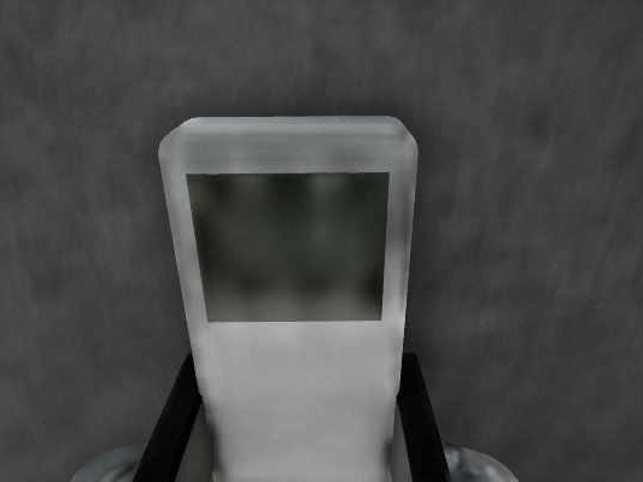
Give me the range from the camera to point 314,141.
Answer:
70mm.
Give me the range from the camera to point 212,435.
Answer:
96mm.
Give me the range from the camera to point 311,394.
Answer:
91mm.
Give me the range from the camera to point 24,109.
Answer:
109mm.
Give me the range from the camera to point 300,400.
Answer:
92mm.
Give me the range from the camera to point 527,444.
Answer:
136mm.
